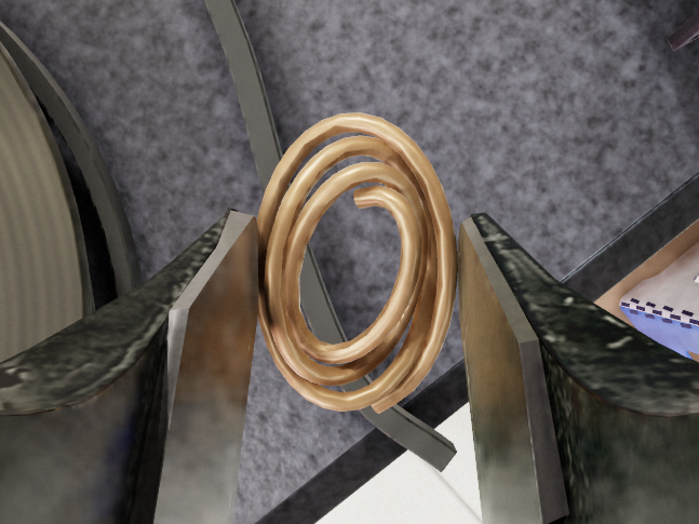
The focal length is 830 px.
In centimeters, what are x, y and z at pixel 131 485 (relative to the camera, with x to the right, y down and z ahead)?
(-2.2, 2.3, 8.6)

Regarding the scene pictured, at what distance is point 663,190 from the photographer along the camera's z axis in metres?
0.227

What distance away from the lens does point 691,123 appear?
0.226 m

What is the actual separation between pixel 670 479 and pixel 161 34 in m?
0.202

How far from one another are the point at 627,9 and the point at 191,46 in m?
0.120

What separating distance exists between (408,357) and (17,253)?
0.333ft

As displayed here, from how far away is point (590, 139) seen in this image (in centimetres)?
22.7

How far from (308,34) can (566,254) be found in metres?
0.093

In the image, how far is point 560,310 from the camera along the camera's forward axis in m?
0.098

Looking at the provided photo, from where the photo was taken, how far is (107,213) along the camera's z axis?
22.0 cm

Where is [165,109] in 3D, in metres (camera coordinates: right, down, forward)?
(-0.050, -0.042, 0.228)

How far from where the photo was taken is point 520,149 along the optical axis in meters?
0.227

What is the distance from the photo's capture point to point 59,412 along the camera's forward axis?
6.6 centimetres

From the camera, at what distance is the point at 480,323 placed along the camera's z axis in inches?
4.87

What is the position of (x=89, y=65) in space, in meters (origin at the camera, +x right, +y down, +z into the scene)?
(-0.071, -0.054, 0.228)

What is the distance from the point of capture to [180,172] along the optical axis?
22.9cm
